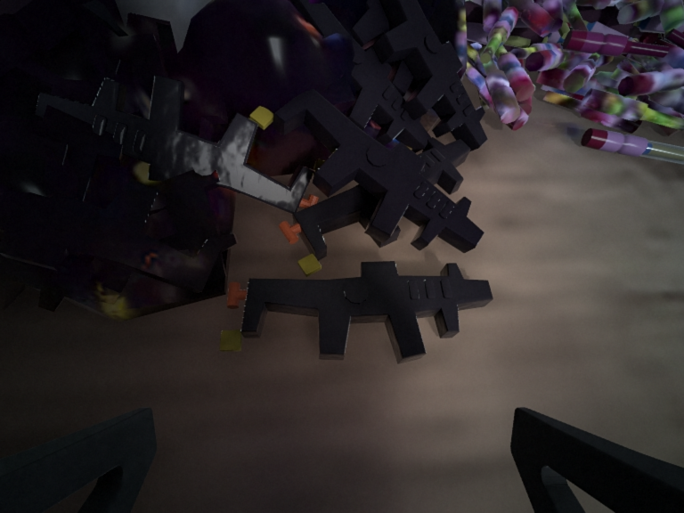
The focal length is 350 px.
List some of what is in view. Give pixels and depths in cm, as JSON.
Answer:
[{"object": "mottled tube", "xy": [495, 87], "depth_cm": 19.5}, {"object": "small black toy gun", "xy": [390, 298], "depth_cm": 14.5}]

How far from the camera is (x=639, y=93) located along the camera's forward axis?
19.3cm

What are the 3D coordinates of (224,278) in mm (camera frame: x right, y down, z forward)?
(-51, 9, 153)

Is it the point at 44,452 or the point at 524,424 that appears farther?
the point at 524,424

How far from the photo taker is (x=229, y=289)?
144 mm

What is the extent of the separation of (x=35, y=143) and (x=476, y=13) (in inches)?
9.89

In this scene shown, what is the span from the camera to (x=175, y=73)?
5.98 inches

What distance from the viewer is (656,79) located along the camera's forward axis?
0.620ft

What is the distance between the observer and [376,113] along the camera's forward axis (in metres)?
0.182

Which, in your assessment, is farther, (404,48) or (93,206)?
(404,48)

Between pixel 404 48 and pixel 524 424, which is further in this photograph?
pixel 404 48

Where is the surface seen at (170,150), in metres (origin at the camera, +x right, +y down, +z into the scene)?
(-0.069, -0.043, 0.142)

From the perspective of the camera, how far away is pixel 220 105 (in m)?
0.152

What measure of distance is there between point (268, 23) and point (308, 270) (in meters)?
0.099

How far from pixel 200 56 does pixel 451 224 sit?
0.417ft

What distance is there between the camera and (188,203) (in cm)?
14.7

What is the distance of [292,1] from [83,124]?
104 mm

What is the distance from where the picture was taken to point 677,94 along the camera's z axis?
0.197m
